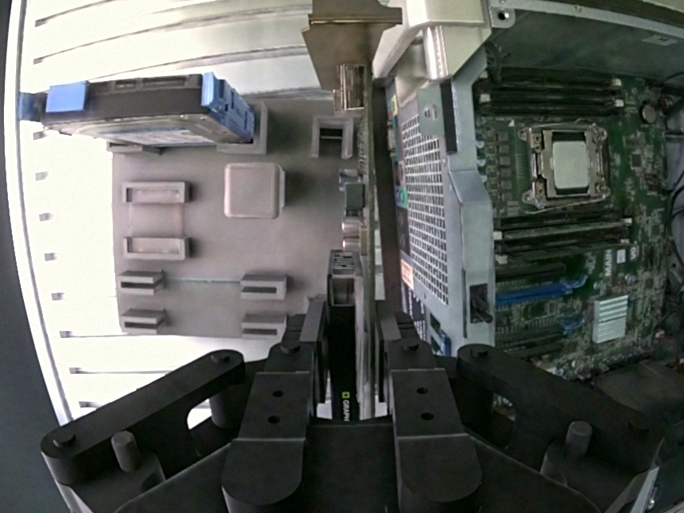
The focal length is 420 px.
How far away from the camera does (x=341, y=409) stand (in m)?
0.142

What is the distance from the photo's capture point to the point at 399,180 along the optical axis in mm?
323

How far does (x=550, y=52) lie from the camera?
0.291 metres

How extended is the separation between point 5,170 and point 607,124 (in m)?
1.584

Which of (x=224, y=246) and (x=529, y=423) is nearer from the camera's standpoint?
(x=529, y=423)

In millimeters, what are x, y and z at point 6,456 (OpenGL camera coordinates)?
(-1424, -868, -1267)

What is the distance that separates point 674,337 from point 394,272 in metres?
0.375

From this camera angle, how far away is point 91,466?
0.068m

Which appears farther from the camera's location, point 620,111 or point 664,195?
point 664,195

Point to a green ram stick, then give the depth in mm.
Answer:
[546, 230], 332 mm

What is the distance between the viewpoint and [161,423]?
0.275 ft

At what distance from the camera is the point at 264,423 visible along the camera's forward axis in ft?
0.240

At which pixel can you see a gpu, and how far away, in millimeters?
(344,65), 119 millimeters

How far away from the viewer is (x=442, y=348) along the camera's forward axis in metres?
0.241

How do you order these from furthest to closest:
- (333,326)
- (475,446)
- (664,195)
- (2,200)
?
(2,200) > (664,195) > (333,326) > (475,446)

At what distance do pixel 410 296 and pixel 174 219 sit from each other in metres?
0.214

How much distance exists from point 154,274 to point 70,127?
16.8cm

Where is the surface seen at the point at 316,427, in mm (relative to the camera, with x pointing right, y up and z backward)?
(-5, -35, -81)

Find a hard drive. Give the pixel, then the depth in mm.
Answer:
(129, 121), 193 mm

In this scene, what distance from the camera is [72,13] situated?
1.046 ft

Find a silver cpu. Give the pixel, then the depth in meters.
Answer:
(574, 153), 0.335 meters
